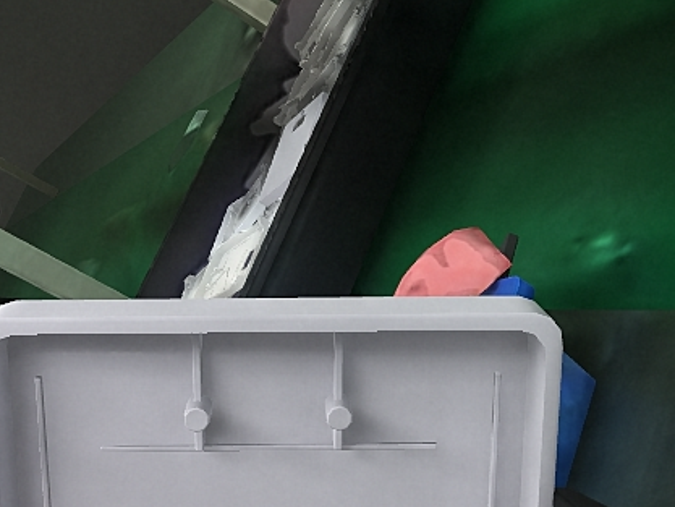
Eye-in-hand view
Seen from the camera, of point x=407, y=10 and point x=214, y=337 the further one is point x=407, y=10.
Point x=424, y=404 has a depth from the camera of 125 millimeters.
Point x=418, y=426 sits 125 millimeters from the camera.
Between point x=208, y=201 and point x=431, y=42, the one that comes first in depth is point x=431, y=42.
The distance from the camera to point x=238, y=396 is 123 millimeters.
